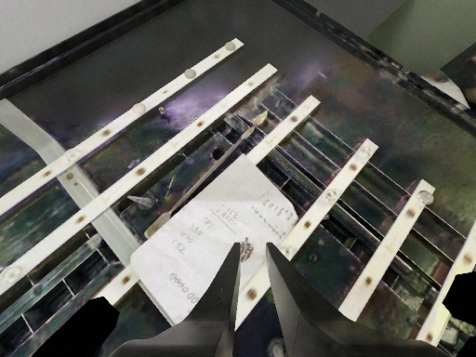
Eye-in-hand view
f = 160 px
tool tip to the grey spike @ (147, 204) (m): 0.12
fingertip move to pixel (98, 26) (m; count right and up and forward as positive): -0.17, +0.19, +0.14
TCP to pixel (329, 116) along tool axis (m): 0.14
pixel (11, 235) along-axis offset from the fingertips (m): 0.04
